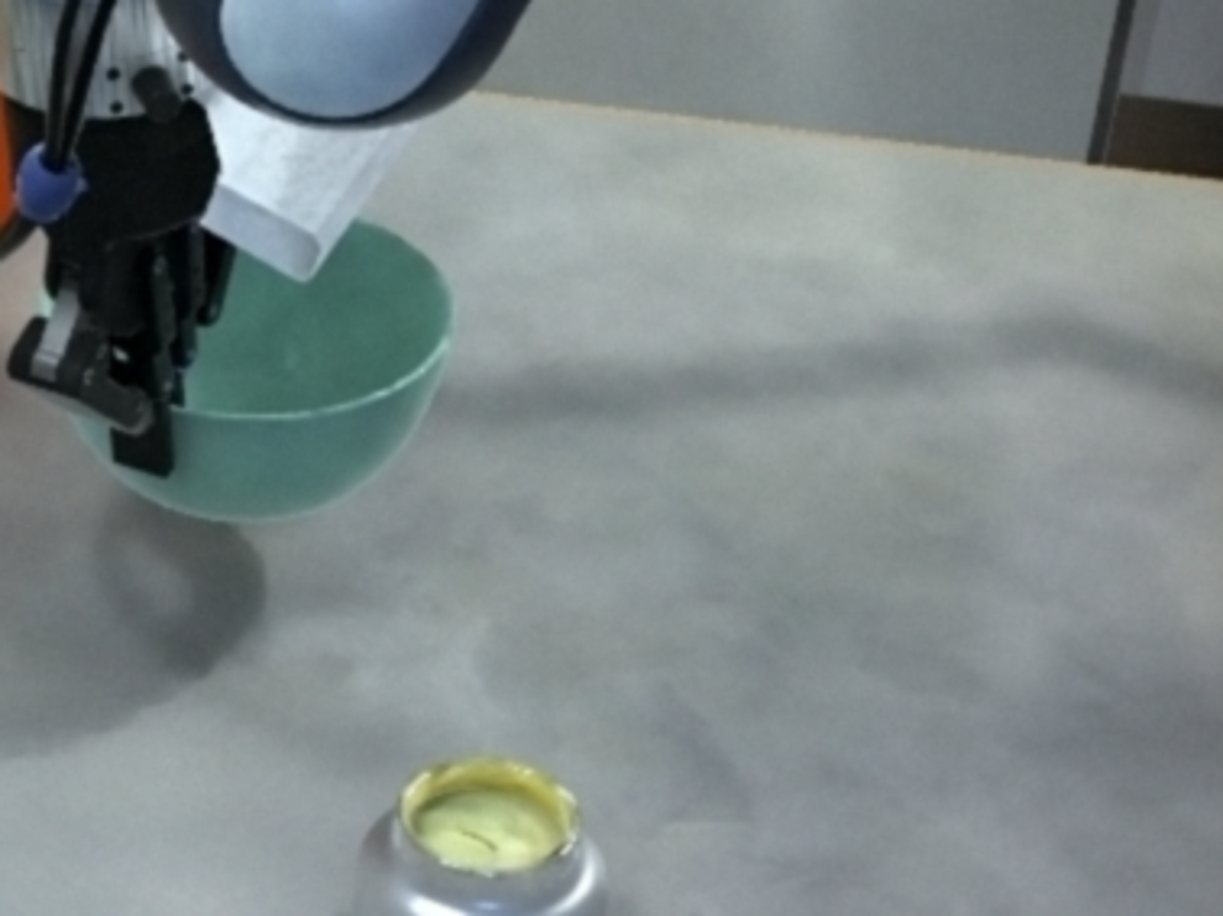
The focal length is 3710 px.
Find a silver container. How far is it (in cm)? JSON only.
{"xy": [503, 843], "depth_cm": 119.2}
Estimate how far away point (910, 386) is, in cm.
151.4
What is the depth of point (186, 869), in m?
1.25
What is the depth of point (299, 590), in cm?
138.0
